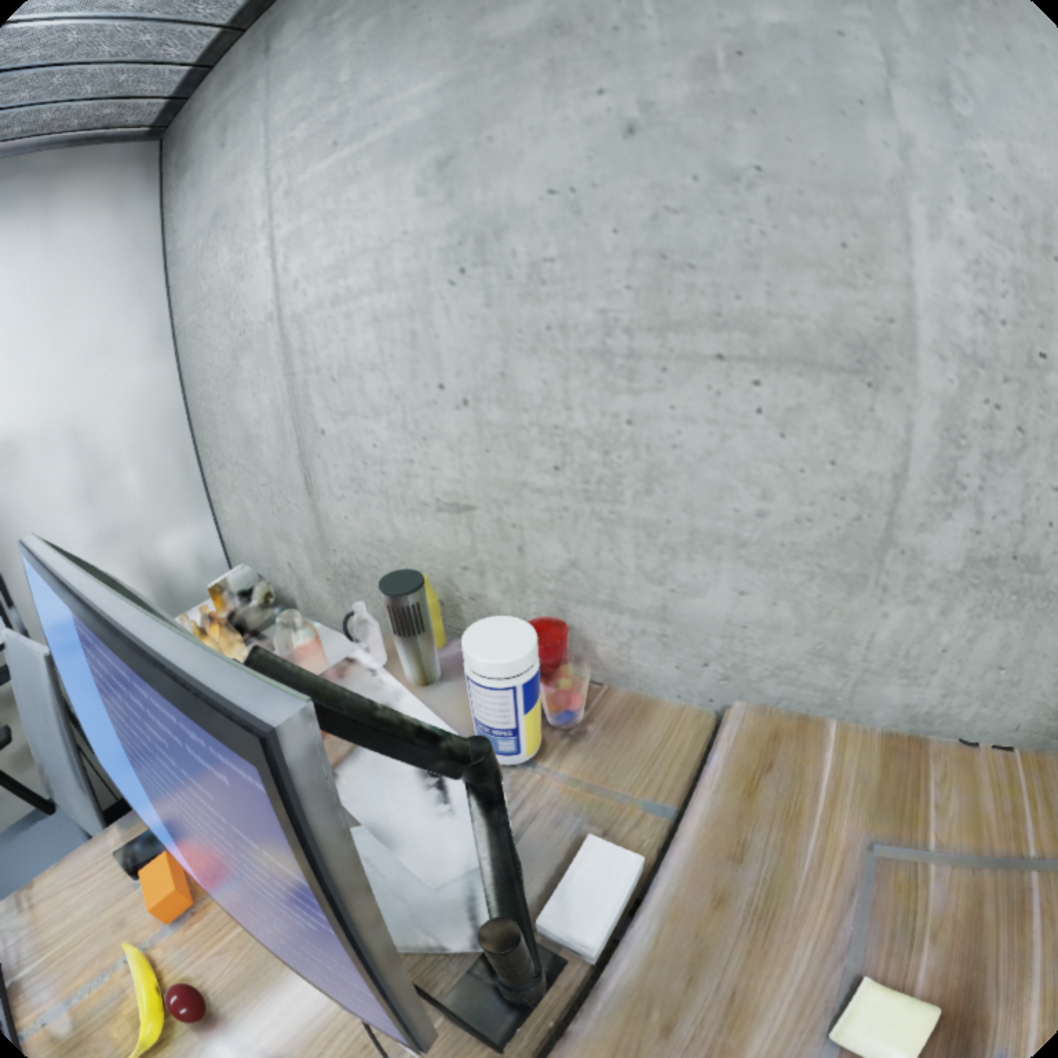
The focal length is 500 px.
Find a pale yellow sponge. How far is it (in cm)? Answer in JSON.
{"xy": [865, 988], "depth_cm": 26.4}
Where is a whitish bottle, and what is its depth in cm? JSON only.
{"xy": [371, 652], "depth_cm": 92.2}
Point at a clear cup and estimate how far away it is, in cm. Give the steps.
Location: (566, 714)
Opposite edges: (565, 651), (565, 728)
Apparent size = 728 - 651 = 77 px
Physical size ≈ 12.6 cm
Depth = focal length · physical size / apparent size = 500 · 12.6 / 77 = 81.8 cm
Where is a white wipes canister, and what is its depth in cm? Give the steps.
Location: (510, 693)
Opposite edges: (468, 694), (539, 686)
Apparent size = √((539 - 468)² + (694 - 686)²) = 71 px
Physical size ≈ 9.9 cm
Depth = focal length · physical size / apparent size = 500 · 9.9 / 71 = 69.7 cm
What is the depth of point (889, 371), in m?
0.46
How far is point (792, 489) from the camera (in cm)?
57.8
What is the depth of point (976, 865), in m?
0.34
